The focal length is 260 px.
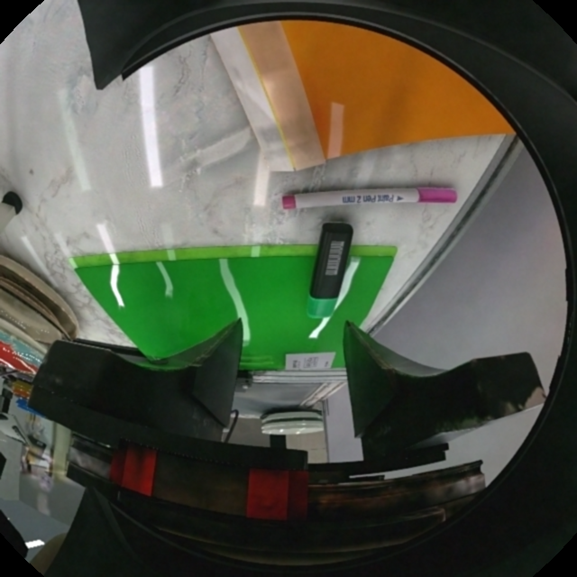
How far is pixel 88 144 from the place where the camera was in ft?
0.377

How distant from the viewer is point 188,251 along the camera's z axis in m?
0.200

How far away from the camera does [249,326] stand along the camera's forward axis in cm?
29.4

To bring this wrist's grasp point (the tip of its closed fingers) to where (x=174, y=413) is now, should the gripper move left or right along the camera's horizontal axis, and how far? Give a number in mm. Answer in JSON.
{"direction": "left", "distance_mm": 37}

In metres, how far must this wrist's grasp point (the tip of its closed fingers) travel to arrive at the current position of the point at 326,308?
0.096

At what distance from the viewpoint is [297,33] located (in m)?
0.075

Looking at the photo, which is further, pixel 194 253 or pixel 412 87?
pixel 194 253

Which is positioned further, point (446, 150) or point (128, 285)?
point (128, 285)

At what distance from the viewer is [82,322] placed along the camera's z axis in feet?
0.969

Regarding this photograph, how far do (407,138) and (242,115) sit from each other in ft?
0.306

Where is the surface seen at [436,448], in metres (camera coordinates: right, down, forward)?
(0.051, 0.055, 0.067)

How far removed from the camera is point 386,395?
77 millimetres

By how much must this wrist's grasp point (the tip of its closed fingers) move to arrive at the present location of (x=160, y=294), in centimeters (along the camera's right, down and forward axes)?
(-13.0, -1.2, 9.2)

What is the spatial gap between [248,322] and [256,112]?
8.58 inches

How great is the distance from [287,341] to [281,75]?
28.5 cm

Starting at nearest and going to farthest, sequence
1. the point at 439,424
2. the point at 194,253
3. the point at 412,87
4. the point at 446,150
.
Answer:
the point at 439,424, the point at 412,87, the point at 446,150, the point at 194,253

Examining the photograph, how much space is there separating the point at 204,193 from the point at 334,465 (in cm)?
16.6

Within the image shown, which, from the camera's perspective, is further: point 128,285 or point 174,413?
point 128,285

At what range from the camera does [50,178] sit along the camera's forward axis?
125 mm

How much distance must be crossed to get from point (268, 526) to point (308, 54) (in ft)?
0.494

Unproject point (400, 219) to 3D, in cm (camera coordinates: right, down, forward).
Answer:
(8.7, -5.3, 18.4)

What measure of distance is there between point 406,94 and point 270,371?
438mm

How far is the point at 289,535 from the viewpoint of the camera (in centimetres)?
2.3

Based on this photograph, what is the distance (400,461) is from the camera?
0.220ft

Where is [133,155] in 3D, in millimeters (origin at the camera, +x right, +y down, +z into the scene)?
(-98, -84, 129)

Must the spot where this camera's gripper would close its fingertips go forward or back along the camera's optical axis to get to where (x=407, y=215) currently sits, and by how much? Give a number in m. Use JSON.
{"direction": "forward", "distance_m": 0.032}

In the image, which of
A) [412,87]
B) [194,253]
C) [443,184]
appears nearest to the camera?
[412,87]
